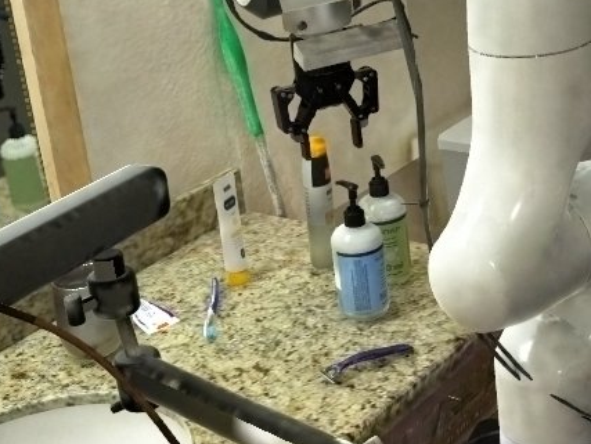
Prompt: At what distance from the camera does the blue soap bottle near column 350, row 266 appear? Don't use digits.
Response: five feet

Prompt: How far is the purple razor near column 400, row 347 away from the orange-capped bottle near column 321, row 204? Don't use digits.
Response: one foot

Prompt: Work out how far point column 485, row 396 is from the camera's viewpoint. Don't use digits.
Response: six feet

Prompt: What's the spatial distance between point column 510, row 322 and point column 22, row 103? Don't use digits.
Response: three feet

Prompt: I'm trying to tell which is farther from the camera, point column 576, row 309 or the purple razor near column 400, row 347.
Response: the purple razor near column 400, row 347

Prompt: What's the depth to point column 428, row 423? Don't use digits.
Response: five feet

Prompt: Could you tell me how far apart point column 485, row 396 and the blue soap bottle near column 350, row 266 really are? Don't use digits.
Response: one foot

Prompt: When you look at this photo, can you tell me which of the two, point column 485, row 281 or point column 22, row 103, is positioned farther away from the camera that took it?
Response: point column 22, row 103

